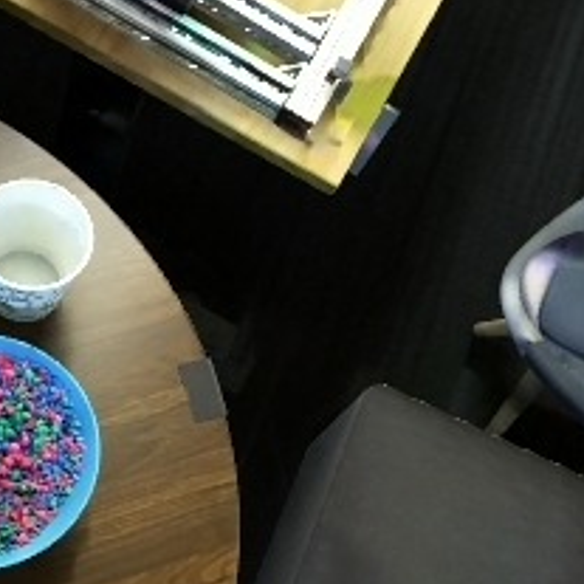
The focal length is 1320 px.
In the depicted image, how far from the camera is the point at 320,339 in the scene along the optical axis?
2.278m

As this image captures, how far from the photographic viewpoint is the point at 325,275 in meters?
2.326

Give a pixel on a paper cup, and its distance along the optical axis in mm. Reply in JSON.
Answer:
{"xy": [52, 235], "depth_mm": 1056}

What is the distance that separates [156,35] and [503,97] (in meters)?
1.282

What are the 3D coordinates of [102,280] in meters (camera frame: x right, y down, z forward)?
(-0.155, -0.009, 1.103)

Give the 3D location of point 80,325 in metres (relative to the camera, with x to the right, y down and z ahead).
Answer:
(-0.171, 0.028, 1.085)

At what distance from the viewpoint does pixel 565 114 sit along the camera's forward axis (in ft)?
8.489

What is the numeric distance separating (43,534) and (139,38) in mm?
641

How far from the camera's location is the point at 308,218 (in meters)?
2.357

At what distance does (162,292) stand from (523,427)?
133.6cm

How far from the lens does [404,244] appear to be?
2.389 metres

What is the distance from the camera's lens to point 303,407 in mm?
2226

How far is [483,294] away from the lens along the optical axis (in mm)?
2394

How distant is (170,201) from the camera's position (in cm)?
229.9
